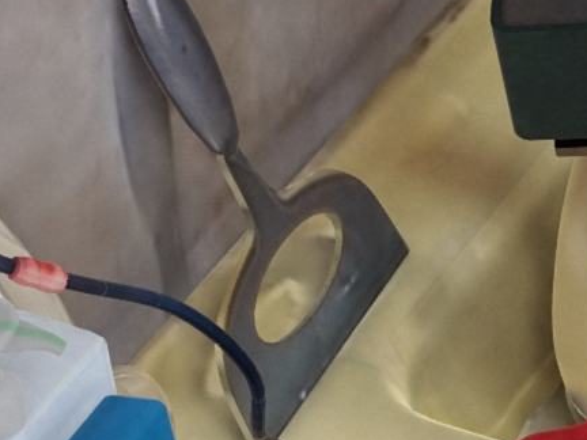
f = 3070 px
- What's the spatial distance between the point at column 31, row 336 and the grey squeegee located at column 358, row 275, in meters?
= 0.30
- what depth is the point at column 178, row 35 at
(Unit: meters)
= 1.37
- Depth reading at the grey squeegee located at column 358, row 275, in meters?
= 1.47
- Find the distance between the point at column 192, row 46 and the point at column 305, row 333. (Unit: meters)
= 0.15
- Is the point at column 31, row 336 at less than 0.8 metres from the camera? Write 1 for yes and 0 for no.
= 0
